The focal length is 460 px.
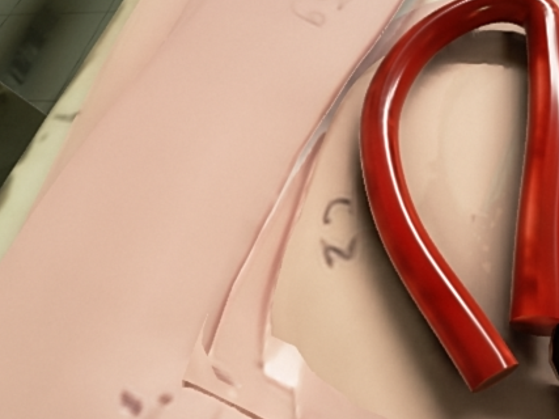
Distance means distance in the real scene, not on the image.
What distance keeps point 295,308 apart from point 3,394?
56 mm

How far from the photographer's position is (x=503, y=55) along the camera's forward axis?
10.8 centimetres

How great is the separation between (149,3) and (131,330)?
11.6 centimetres

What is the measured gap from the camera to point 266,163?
0.352 ft

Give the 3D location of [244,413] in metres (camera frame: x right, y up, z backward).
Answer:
(-0.005, -0.034, -0.081)

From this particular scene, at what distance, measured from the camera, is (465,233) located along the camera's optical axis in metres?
0.089

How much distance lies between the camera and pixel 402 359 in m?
0.081

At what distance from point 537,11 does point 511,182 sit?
0.045 m

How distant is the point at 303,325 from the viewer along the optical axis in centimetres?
9.0

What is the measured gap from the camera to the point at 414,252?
8.1 cm

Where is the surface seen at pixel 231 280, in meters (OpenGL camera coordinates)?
(-0.008, -0.014, -0.095)

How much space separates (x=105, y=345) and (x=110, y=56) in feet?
0.311

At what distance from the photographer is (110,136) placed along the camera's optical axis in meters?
0.126

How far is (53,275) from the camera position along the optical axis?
10.8 centimetres

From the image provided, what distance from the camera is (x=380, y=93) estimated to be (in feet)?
0.332

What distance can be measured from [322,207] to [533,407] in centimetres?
5.5

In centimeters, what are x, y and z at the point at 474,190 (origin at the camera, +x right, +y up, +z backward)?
(4.3, 0.4, -9.2)
